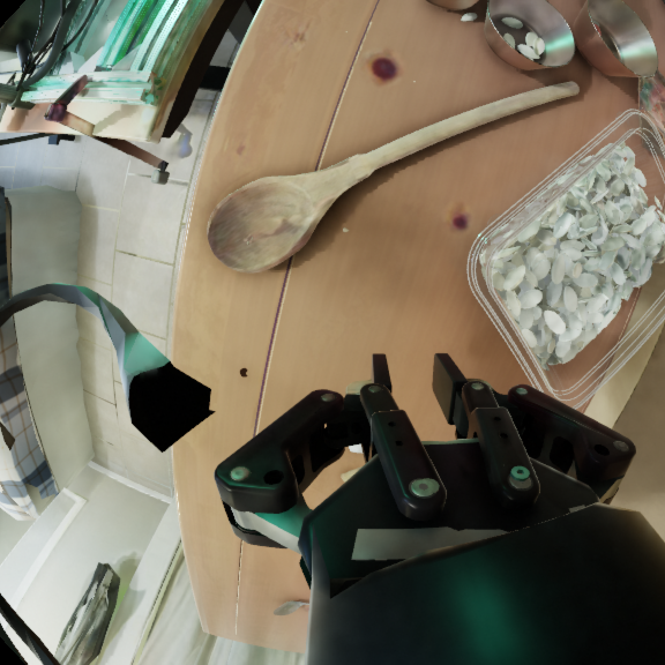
The gripper's remaining advance to be level with the wooden spoon at 256,243 is 5.6 centimeters.
With the gripper as reference, the measuring cup at 562,49 sits to the right.
Aligning the claw with the wooden spoon at 256,243 in the gripper's own frame takes 9.3 centimeters to the left and 6.4 centimeters up.
Depth-wise, along the approach, pixel 454,99 lies in front of the fingers by 6.6 centimeters.
Distance from the claw tips to pixel 202,333 is estimated at 16.0 centimeters.
